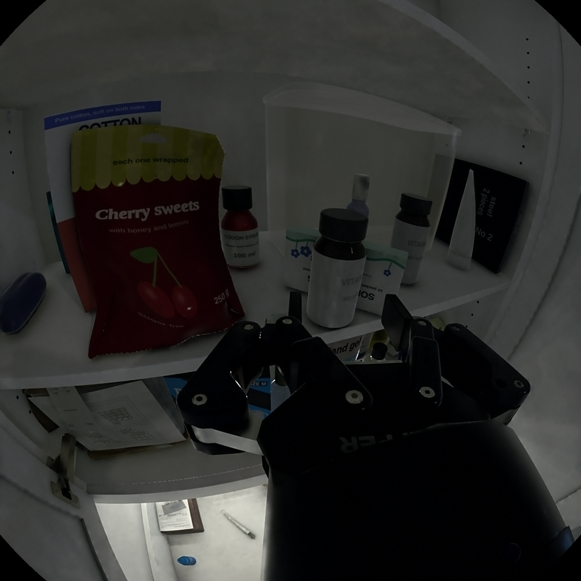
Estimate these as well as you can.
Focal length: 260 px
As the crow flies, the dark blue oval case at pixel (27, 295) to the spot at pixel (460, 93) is 613 mm.
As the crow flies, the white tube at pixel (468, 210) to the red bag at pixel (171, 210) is 399 mm.
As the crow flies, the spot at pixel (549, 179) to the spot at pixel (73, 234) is 622 mm.
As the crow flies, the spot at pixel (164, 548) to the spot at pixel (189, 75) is 1095 mm.
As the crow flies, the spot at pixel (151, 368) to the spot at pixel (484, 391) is 218 mm.
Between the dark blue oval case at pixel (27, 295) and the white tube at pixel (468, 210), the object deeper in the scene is the white tube.
